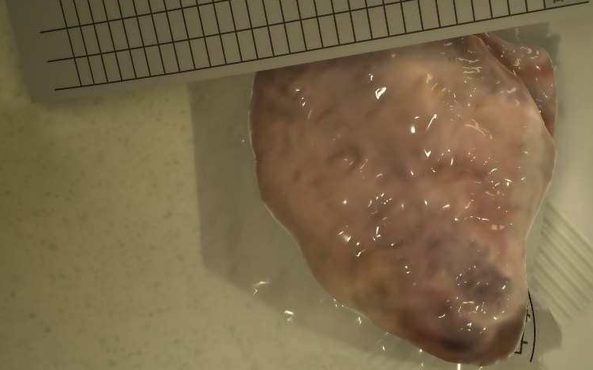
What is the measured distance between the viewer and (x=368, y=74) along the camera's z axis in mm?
486

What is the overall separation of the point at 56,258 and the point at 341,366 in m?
0.16

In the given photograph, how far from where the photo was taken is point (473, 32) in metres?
0.47

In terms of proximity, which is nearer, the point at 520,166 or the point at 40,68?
the point at 520,166

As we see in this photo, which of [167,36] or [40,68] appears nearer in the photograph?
[167,36]

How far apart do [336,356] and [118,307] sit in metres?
0.11

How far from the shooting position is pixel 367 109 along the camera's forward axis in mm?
485

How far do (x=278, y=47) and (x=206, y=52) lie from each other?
37mm

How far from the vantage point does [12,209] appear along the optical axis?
1.717 ft

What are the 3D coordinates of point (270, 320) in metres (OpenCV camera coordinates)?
(-0.013, 0.068, 0.495)

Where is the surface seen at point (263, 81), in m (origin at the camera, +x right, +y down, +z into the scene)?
(-0.017, -0.053, 0.504)

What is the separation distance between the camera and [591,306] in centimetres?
48.1

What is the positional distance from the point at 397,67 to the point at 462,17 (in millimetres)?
40

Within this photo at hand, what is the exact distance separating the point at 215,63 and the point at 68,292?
0.459 feet

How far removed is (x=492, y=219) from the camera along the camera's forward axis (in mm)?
467

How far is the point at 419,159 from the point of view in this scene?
18.77 inches

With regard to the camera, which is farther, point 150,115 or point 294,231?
point 150,115

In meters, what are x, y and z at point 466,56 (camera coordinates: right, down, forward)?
(0.084, -0.063, 0.489)

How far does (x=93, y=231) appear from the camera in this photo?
51.6 cm

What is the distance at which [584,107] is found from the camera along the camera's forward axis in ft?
1.67

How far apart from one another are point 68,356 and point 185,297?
0.215ft
